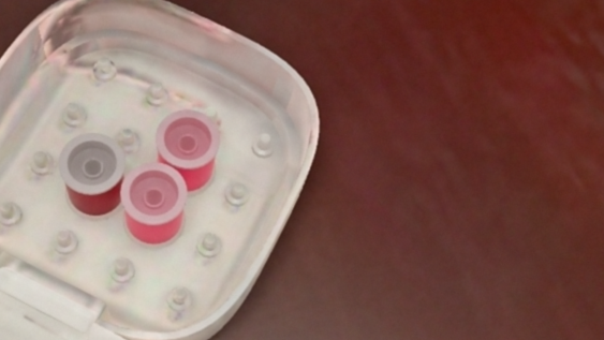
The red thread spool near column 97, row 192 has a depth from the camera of 12.0 inches.
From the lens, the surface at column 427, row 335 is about 13.1 inches away.
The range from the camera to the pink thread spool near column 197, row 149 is 12.7 inches.
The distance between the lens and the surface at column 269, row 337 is 12.8 inches.
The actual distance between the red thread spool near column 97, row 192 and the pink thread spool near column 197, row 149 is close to 1.6 inches.
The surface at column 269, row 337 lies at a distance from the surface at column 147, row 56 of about 4.8 inches.
